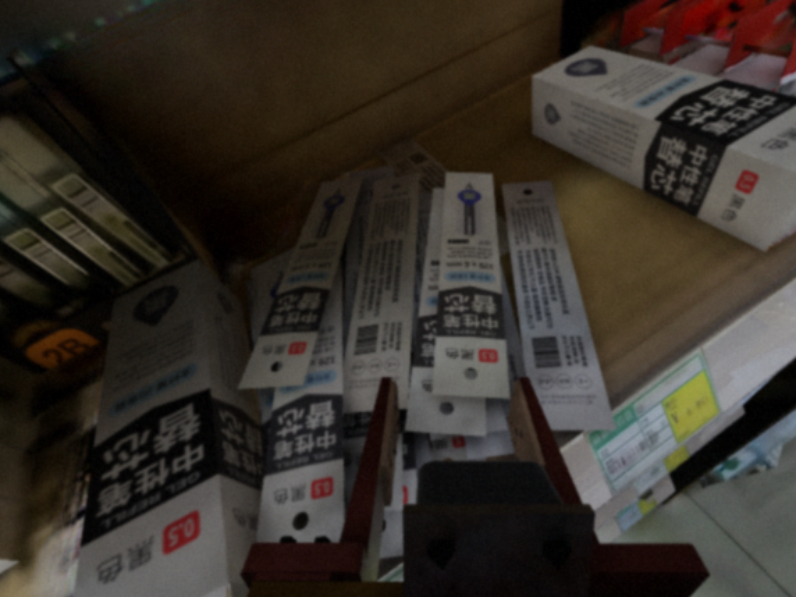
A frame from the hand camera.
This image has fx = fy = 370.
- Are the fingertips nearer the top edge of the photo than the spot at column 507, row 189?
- No.
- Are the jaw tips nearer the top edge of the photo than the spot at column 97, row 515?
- Yes.
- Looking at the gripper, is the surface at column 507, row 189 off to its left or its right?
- Right.
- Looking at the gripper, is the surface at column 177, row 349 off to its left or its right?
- Left.
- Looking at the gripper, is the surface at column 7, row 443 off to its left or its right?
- Left.
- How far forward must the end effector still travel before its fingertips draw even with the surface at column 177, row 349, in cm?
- Roughly 4.7 centimetres.
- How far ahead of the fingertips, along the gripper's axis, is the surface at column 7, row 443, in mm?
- Roughly 19 millimetres.
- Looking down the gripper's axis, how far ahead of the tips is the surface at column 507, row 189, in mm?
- Roughly 173 millimetres.
